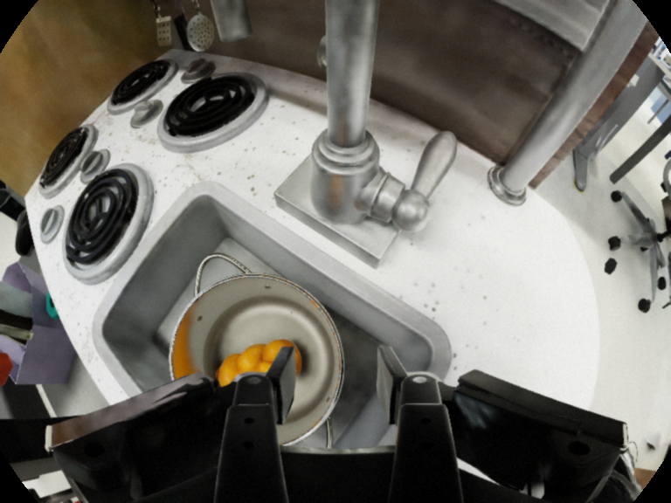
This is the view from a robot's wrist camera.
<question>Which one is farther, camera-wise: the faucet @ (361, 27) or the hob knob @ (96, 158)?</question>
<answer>the hob knob</answer>
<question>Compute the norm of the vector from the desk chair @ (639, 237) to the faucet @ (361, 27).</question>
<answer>157.6 centimeters</answer>
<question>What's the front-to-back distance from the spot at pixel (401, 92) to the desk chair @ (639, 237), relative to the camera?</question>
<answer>46.2 centimeters</answer>
